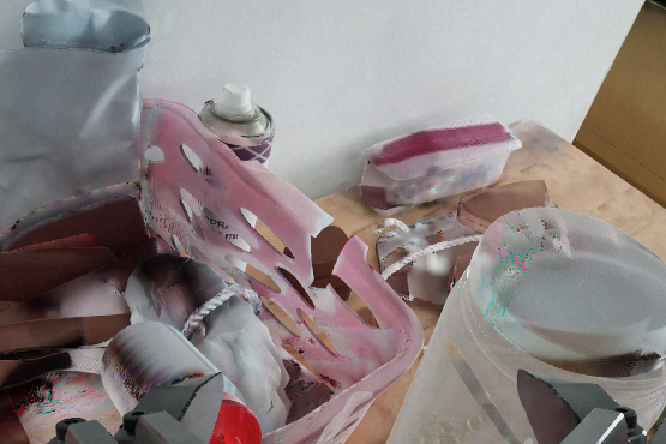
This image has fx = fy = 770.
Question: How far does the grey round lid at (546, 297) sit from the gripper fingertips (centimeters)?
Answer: around 15.9 cm

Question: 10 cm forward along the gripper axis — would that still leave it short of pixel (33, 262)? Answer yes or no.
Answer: yes

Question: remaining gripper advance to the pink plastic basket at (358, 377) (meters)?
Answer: around 0.224 m

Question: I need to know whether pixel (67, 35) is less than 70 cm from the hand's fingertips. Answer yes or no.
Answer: yes

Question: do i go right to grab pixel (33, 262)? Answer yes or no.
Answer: no

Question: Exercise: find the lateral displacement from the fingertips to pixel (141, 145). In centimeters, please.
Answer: left by 14.6 cm

